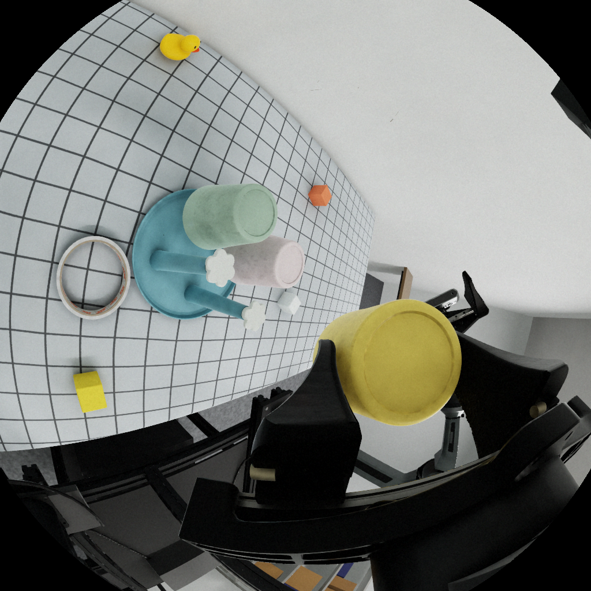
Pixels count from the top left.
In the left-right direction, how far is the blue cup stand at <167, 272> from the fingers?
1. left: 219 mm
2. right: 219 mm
1
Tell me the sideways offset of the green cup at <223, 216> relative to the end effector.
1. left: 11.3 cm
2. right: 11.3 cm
1
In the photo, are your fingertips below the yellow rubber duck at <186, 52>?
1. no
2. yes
2
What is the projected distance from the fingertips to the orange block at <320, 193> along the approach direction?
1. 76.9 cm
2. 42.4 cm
2
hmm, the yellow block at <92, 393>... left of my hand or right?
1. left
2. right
1
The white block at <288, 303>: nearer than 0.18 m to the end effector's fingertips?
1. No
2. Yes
1
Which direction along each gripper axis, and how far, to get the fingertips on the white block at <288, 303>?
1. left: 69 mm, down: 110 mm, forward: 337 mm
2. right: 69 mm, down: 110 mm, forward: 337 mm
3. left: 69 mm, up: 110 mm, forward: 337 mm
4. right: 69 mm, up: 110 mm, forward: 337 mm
1
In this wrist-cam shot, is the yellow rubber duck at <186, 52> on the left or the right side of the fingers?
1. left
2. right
1
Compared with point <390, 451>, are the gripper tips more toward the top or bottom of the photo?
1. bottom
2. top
2
